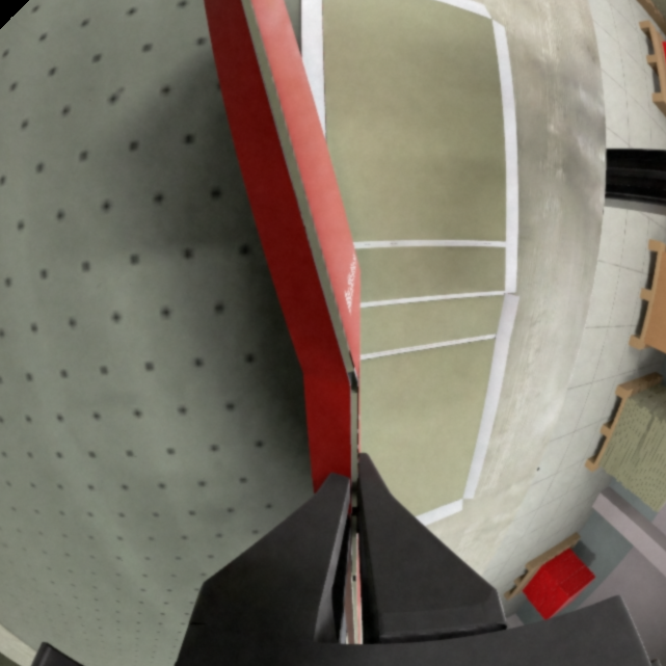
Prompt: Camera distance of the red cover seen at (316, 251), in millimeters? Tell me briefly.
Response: Looking through the camera, the red cover seen at (316, 251) is about 67 mm away.

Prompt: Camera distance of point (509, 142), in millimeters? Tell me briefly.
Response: Looking through the camera, point (509, 142) is about 235 mm away.

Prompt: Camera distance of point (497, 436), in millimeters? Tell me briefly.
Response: Looking through the camera, point (497, 436) is about 355 mm away.

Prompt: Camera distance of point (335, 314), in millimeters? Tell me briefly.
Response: Looking through the camera, point (335, 314) is about 71 mm away.

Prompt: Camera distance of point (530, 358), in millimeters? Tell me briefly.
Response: Looking through the camera, point (530, 358) is about 328 mm away.

